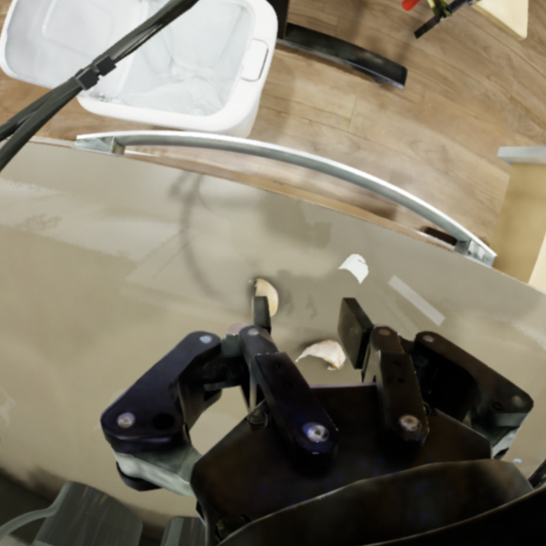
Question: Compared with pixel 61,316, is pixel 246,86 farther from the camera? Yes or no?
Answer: yes

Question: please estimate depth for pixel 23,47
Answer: 28.1 cm

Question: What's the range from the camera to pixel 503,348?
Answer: 28.8 cm

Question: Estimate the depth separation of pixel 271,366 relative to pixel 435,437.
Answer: 2.1 cm

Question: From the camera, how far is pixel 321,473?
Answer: 6.3 cm

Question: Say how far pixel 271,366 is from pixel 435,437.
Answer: 5.3 cm

